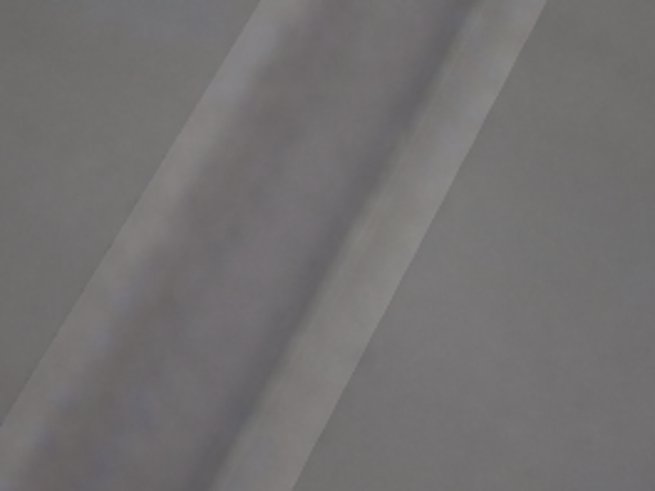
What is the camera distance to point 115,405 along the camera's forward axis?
29.2 cm

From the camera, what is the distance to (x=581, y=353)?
0.302 m

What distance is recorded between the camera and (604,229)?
313 millimetres

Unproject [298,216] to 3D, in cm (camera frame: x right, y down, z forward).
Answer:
(-0.6, -0.6, 31.4)

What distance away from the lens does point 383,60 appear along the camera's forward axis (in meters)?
0.329

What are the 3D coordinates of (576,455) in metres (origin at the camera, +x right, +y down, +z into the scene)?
(0.050, 0.042, 0.295)

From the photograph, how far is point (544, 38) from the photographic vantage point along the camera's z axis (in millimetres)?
327

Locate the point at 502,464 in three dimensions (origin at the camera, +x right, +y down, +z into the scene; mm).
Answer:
(35, 44, 292)

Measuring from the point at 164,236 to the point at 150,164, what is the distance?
0.65 inches

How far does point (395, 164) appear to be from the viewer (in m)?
0.321

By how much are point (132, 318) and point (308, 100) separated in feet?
0.209

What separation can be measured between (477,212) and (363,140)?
0.104 ft

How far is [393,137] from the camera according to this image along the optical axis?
1.068ft

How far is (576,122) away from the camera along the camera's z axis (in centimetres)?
32.0

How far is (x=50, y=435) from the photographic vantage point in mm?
284
